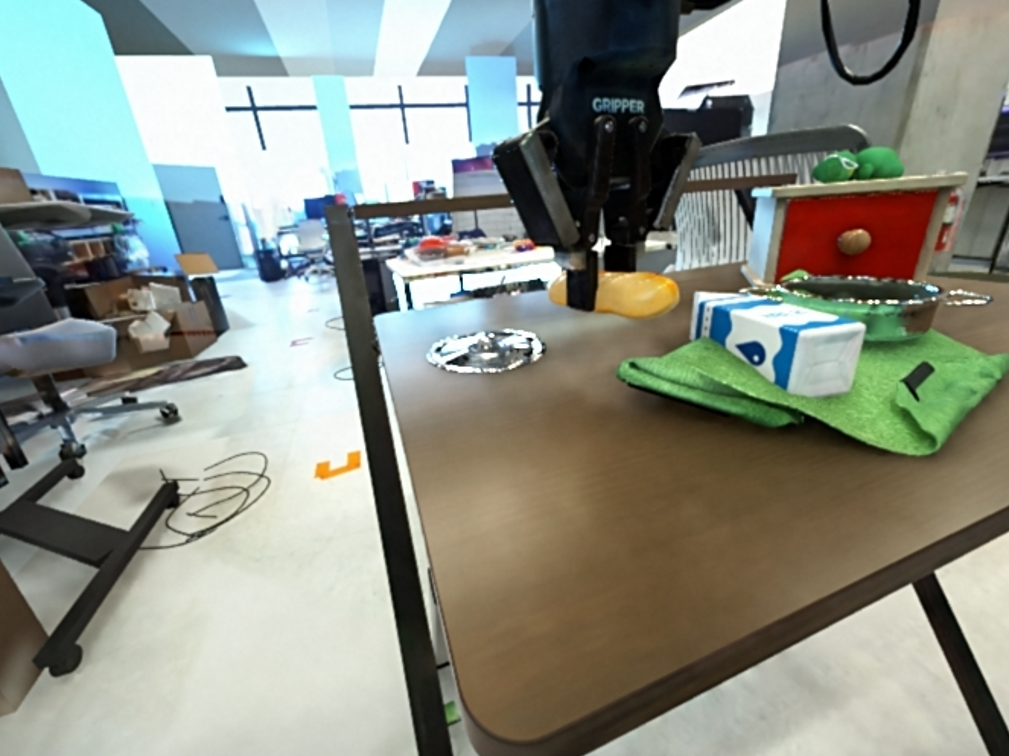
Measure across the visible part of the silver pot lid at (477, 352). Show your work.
True span ~ 9.7 cm
Endpoints: (427, 357), (546, 346)
Span in the image = sqrt((546 - 427)**2 + (357 - 346)**2) = 120 px
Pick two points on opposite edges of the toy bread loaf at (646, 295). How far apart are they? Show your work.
True span ~ 4.6 cm
Endpoints: (596, 294), (678, 297)
Span in the image = sqrt((678 - 596)**2 + (297 - 294)**2) = 82 px
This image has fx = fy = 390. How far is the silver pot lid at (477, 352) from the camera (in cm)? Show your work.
Distance = focal length * true span / span in the image = 390 * 9.7 / 120 = 31.5 cm
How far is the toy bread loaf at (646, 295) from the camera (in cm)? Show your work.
Distance = focal length * true span / span in the image = 390 * 4.6 / 82 = 21.9 cm
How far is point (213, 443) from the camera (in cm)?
158.0
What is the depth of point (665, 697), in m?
0.10
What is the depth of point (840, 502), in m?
0.15
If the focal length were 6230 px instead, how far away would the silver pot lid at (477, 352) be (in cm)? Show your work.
Distance = focal length * true span / span in the image = 6230 * 9.7 / 120 = 503.6 cm
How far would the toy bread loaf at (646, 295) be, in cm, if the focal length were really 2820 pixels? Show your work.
Distance = focal length * true span / span in the image = 2820 * 4.6 / 82 = 158.2 cm
